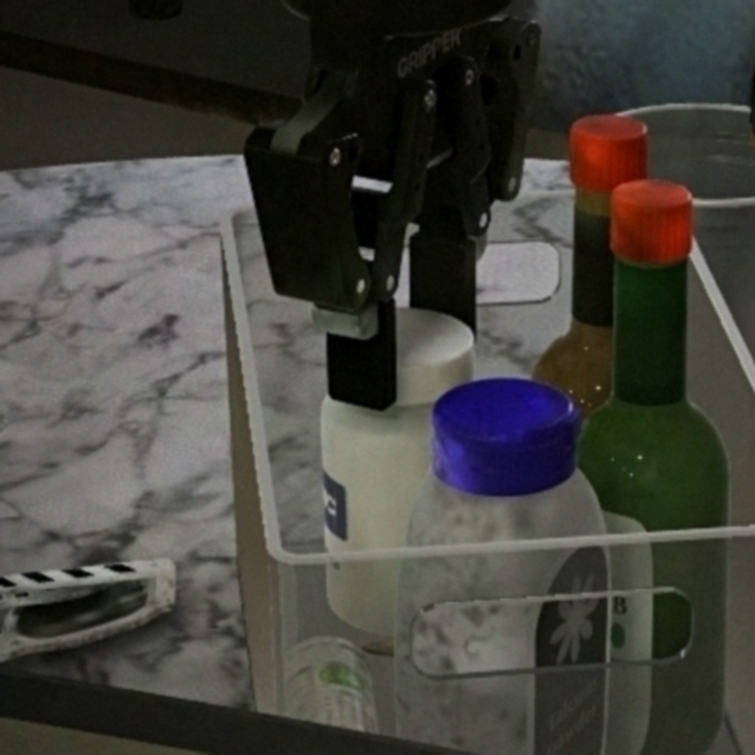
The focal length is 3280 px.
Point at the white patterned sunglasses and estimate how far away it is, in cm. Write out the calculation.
Position in the image: (123, 593)
Opposite edges: (5, 618), (175, 594)
Size in the image = √((175 − 5)² + (618 − 594)²) = 172 px
Physical size ≈ 5.6 cm
Distance = focal length × physical size ÷ size in the image = 3280 × 5.6 ÷ 172 = 106.8 cm
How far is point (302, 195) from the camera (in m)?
0.959
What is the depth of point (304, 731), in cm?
80.3
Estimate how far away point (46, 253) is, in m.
1.377
